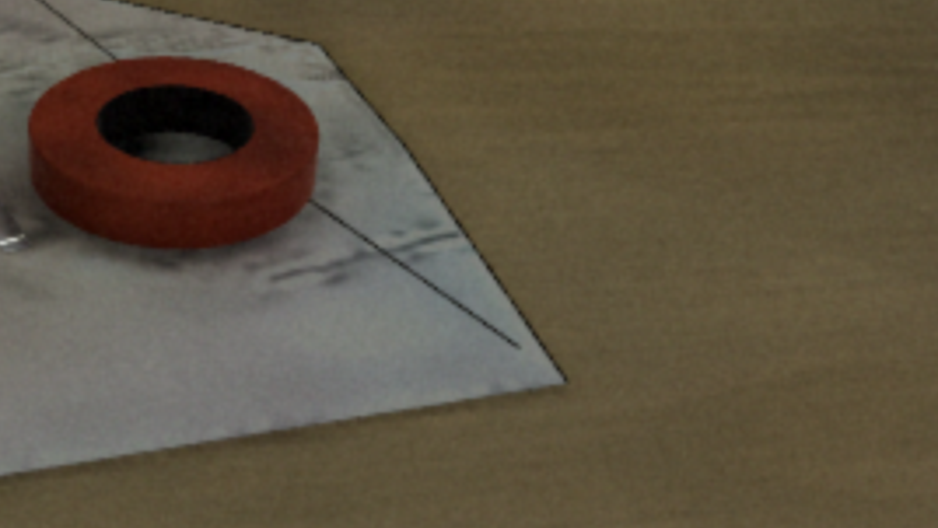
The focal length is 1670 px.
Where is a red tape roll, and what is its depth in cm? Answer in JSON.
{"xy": [75, 124], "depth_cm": 52.3}
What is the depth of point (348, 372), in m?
0.463
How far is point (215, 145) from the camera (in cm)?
55.5
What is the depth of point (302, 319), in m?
0.481
